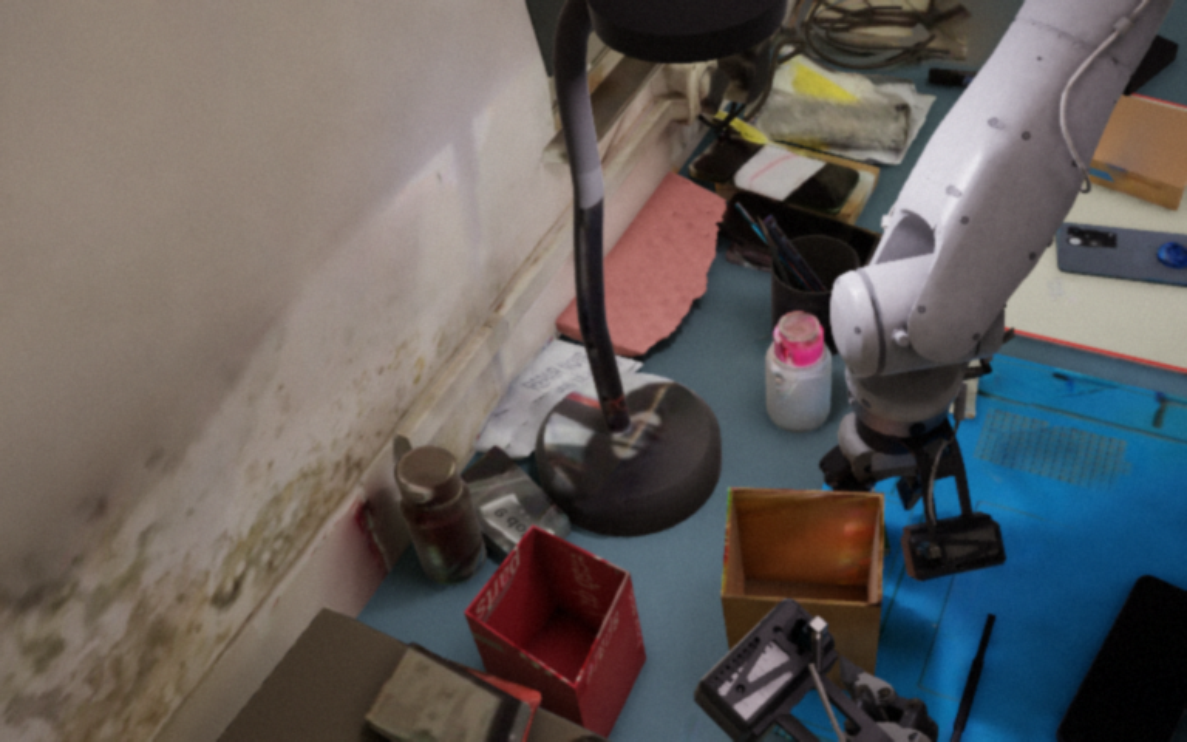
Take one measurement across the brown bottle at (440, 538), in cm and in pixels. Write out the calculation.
Real size: about 5.7 cm
Endpoints: (414, 546), (479, 527)
Apparent size = sqrt((479 - 414)^2 + (546 - 527)^2) = 68 px
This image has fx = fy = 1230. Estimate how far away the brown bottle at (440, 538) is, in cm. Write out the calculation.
Distance = focal length * real size / apparent size = 1230 * 5.7 / 68 = 103.1 cm
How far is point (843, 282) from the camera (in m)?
0.821
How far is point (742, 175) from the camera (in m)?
1.359
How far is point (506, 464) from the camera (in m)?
1.127
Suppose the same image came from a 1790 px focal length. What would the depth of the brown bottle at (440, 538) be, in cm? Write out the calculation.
Distance = focal length * real size / apparent size = 1790 * 5.7 / 68 = 150.0 cm
